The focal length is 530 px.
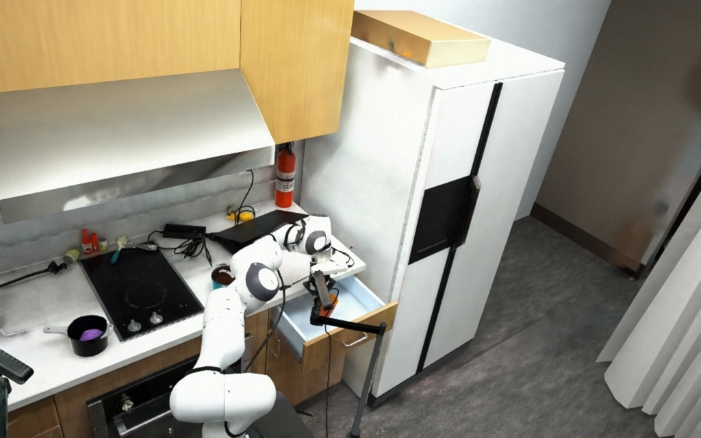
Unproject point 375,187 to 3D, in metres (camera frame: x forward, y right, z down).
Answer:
(2.193, 0.103, -0.128)

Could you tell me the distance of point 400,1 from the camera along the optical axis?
8.134ft

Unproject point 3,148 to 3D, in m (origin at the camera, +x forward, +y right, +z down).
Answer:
(1.305, -0.849, -0.174)

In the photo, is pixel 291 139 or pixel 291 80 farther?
pixel 291 139

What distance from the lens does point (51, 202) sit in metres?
1.335

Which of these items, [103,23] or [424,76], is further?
[424,76]

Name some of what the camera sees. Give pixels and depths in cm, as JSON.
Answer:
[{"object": "refrigerator door", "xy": [510, 111], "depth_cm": 210.8}, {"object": "fire extinguisher", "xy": [283, 187], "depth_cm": 248.3}, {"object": "black pot", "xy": [83, 321], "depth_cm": 172.4}, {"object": "cardboard box", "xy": [440, 42], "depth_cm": 186.2}, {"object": "freezer door", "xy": [453, 108], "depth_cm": 186.1}]

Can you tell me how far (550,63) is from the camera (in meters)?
2.188

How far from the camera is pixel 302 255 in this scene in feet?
7.421

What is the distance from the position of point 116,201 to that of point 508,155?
5.319 feet

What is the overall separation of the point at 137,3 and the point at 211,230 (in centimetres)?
108.2

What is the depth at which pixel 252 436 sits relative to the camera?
166.2 cm

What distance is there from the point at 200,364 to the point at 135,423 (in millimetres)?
752

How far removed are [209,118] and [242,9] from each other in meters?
0.358

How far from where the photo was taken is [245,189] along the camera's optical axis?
245.4 centimetres

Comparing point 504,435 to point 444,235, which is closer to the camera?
point 444,235

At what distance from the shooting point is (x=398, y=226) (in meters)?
2.143

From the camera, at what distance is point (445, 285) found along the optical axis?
2.478m
